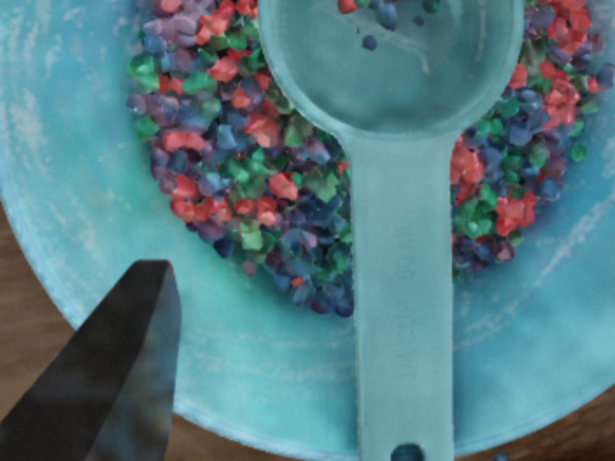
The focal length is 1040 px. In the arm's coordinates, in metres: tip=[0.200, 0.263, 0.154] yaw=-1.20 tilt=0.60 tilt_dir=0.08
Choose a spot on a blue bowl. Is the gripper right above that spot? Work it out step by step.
Blue bowl: at (51, 78)
Going straight down, the gripper lands at: (354, 144)
Error right in the image ≈ -0.066 m
Error up in the image ≈ 0.015 m
Image right, in the arm's axes = (cos(yaw), sin(yaw)) = (cos(-1.20), sin(-1.20)) = (0.362, -0.932)
Image up, in the arm's axes = (-sin(yaw), cos(yaw)) = (0.932, 0.362)
Move = error right * image right + error up * image up = -0.066 * (0.362, -0.932) + 0.015 * (0.932, 0.362) = (-0.010, 0.067) m
New position = tip + move = (0.200, 0.263) + (-0.010, 0.067) = (0.190, 0.330) m
Length of the move = sqrt((-0.010)^2 + 0.067^2) = 0.068 m
Lined up (within 0.02 m)? 0.068 >= 0.02, so no
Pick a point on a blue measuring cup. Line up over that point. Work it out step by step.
Blue measuring cup: at (431, 63)
Going straight down, the gripper lands at: (354, 144)
Error right in the image ≈ 0.025 m
Error up in the image ≈ 0.015 m
Image right, in the arm's axes = (cos(yaw), sin(yaw)) = (cos(-1.20), sin(-1.20)) = (0.362, -0.932)
Image up, in the arm's axes = (-sin(yaw), cos(yaw)) = (0.932, 0.362)
Move = error right * image right + error up * image up = 0.025 * (0.362, -0.932) + 0.015 * (0.932, 0.362) = (0.023, -0.018) m
New position = tip + move = (0.200, 0.263) + (0.023, -0.018) = (0.223, 0.245) m
Length of the move = sqrt(0.023^2 + (-0.018)^2) = 0.029 m
Lined up before the move (within 0.02 m)? 0.029 >= 0.02, so no
